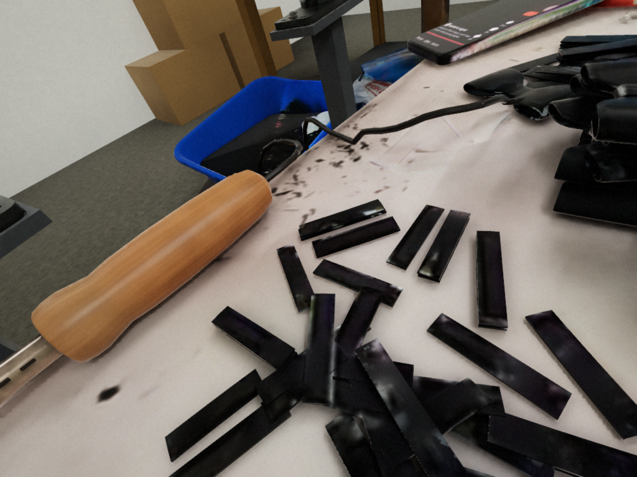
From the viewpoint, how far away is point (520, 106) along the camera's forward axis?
0.190 meters

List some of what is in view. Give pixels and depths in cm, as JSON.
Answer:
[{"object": "black strip", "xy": [425, 431], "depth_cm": 8.4}, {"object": "black smartphone", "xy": [479, 23], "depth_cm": 28.1}]

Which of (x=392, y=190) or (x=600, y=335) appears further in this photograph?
(x=392, y=190)

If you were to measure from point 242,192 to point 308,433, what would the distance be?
0.348 ft

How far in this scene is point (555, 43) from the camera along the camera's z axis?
0.809 feet

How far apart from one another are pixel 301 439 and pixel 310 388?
14 mm

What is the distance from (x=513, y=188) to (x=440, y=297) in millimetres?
71

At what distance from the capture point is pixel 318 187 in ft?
0.609

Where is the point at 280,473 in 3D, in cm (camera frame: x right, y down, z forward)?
(-1.1, 6.7, 9.1)

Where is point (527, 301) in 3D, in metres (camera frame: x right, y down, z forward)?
(0.071, 0.022, 0.109)

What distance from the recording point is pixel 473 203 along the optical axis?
0.484 ft

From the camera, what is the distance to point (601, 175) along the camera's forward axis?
11.4cm

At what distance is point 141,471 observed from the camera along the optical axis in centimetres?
10.0

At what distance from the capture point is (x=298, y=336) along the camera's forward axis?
0.120 metres

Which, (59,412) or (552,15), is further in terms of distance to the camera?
(552,15)

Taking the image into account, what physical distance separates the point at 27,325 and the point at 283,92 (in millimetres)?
1389

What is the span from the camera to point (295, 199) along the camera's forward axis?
18.3cm

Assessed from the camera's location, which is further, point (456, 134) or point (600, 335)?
point (456, 134)
